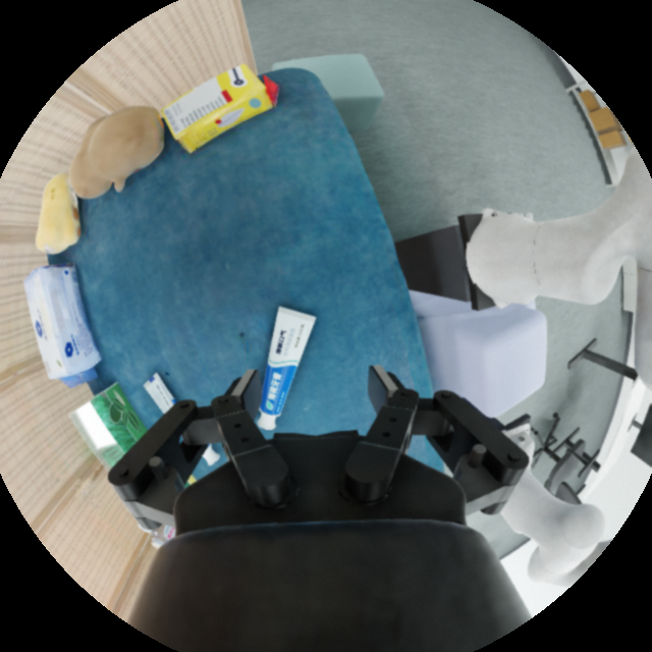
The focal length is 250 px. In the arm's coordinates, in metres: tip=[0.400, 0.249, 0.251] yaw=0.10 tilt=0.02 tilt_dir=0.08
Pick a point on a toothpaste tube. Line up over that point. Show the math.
Toothpaste tube: at (278, 370)
Going straight down, the gripper lands at: (309, 317)
Gap right in the picture ≈ -0.051 m
Gap up in the picture ≈ -0.077 m
Picture right, in the arm's axes = (cos(yaw), sin(yaw)) = (cos(0.10), sin(0.10)) = (0.995, 0.100)
Picture up, in the arm's axes = (-sin(yaw), cos(yaw)) = (-0.100, 0.995)
Move = gap right · picture right + gap up · picture up = -0.051 · (0.995, 0.100) + (-0.077) · (-0.100, 0.995) = (-0.043, -0.082) m
Goal = tip + move = (0.400, 0.249) + (-0.043, -0.082) = (0.357, 0.167) m
Distance to move = √((-0.043)² + (-0.082)²) = 0.093 m
Lined up before the move (within 0.02 m)? 0.093 ≥ 0.02, so no
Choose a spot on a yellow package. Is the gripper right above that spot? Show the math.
Yellow package: at (232, 97)
Going straight down, the gripper lands at: (309, 317)
Gap right in the picture ≈ -0.116 m
Gap up in the picture ≈ 0.365 m
Picture right, in the arm's axes = (cos(yaw), sin(yaw)) = (cos(0.10), sin(0.10)) = (0.995, 0.100)
Picture up, in the arm's axes = (-sin(yaw), cos(yaw)) = (-0.100, 0.995)
Move = gap right · picture right + gap up · picture up = -0.116 · (0.995, 0.100) + 0.365 · (-0.100, 0.995) = (-0.152, 0.352) m
Goal = tip + move = (0.400, 0.249) + (-0.152, 0.352) = (0.248, 0.601) m
Distance to move = √((-0.152)² + 0.352²) = 0.383 m
Lined up (within 0.02 m)? 0.383 ≥ 0.02, so no
